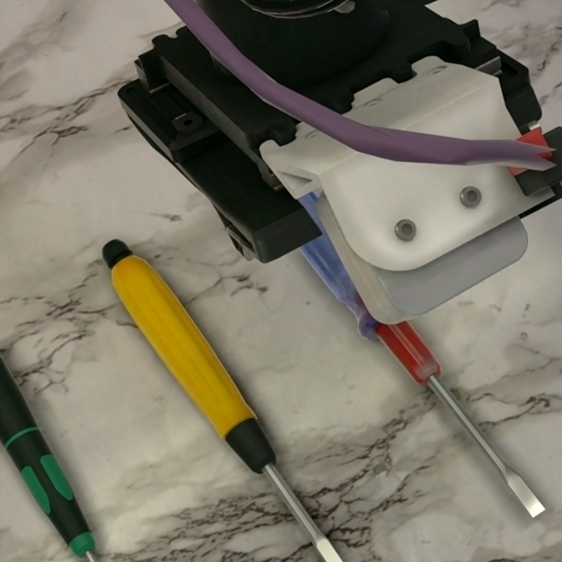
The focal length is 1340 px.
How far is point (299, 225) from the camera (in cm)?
39.0
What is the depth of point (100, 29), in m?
0.649
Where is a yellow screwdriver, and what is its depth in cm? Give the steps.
Position in the image: (226, 405)
Edge pixels: (205, 415), (239, 392)
Size in pixels = √((239 − 205)² + (415 − 392)²) = 41 px
True size ≈ 1.7 cm
Distance from the camera = focal length × true size / size in pixels = 1340 × 1.7 / 41 = 55.6 cm
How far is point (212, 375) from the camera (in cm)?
54.0
